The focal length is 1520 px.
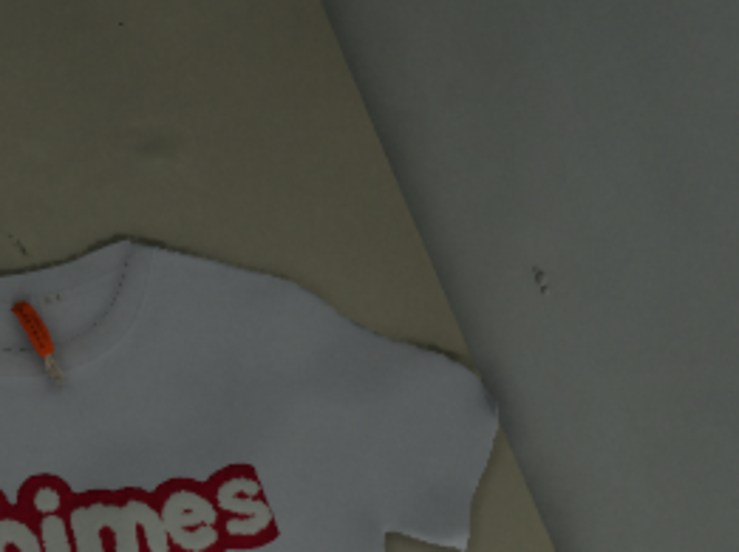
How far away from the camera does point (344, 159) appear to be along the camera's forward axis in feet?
4.358

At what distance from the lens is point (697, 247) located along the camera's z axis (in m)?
1.052

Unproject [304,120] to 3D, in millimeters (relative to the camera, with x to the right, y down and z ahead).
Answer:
(-57, -137, 1330)

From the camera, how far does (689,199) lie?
1.052 metres

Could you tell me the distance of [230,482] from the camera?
3.697 ft

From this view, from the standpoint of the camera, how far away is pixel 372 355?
1.242 meters

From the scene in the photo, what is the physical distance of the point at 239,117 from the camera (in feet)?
4.265

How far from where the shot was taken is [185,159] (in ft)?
4.119

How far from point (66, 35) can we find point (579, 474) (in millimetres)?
554

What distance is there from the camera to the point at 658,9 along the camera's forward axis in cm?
104.7

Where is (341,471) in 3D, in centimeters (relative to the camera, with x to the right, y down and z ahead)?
(-2.2, 15.2, 117.7)

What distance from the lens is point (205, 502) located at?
1112 mm

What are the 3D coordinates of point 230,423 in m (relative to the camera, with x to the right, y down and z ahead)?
(-0.106, 0.112, 1.154)
